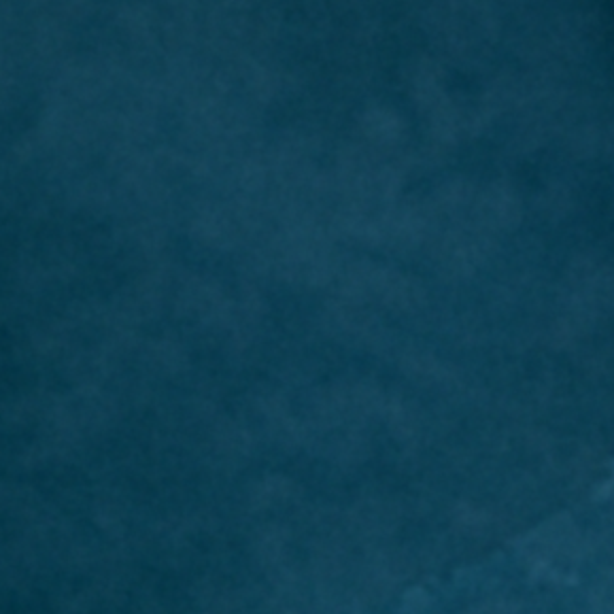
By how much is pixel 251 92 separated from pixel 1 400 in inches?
3.29

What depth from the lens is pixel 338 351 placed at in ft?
0.85

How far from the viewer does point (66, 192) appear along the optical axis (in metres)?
0.25

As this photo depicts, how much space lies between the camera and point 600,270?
24.4cm

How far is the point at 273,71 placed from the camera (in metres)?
0.23

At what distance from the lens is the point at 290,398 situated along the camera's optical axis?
0.27m

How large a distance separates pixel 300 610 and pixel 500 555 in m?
0.04

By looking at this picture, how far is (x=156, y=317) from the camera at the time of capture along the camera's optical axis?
260 mm

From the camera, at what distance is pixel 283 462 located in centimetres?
27.4

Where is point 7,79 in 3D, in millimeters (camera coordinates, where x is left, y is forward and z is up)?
(50, 239, 38)

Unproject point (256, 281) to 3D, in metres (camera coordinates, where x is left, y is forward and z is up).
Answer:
(0.009, 0.253, 0.005)

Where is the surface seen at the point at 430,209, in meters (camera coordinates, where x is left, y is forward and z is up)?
(-0.022, 0.242, 0.017)

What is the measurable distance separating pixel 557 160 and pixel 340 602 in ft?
0.36

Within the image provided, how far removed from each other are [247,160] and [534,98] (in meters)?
0.05

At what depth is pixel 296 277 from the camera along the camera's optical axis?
9.92 inches

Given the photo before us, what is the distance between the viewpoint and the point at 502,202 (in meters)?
0.24

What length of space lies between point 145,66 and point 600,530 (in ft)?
0.41

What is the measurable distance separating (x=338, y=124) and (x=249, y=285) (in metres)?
0.04
